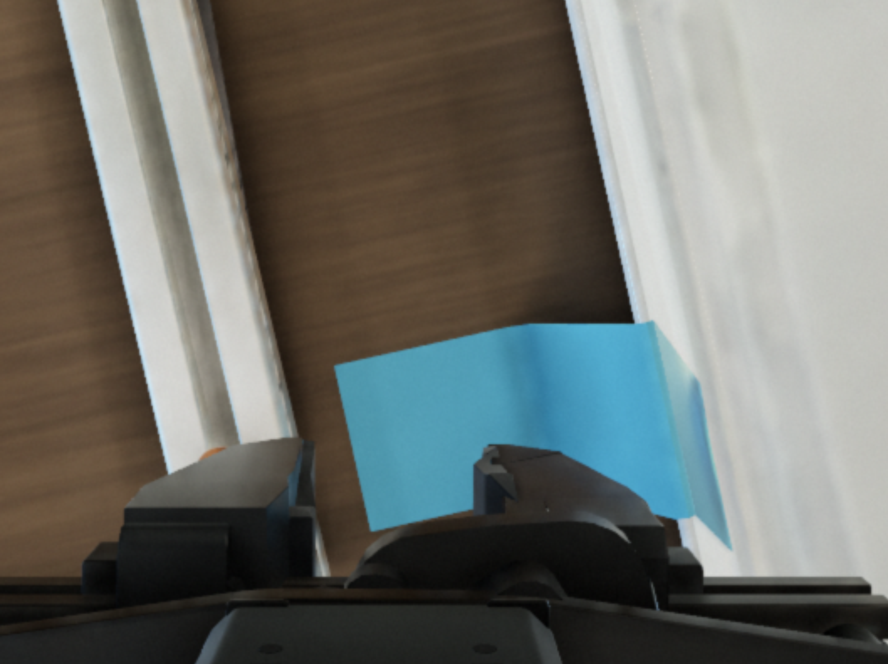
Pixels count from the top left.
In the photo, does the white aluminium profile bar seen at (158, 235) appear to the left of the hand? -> Yes
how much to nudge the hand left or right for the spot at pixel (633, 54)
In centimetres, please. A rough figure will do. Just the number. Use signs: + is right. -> 4
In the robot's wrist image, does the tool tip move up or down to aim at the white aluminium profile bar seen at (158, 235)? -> up
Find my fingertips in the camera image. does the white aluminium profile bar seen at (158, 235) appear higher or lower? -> Higher
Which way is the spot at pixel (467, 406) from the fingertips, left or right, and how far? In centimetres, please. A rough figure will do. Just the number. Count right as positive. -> 1
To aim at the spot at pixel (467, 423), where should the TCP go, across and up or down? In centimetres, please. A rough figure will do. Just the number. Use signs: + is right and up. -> 1, 0
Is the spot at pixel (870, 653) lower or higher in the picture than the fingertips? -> Lower
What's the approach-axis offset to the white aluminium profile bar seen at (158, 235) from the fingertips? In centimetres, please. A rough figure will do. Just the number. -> 3
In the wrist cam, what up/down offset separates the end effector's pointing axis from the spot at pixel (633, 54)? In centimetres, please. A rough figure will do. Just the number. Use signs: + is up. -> 7
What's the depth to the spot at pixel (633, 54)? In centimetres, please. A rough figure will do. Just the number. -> 22
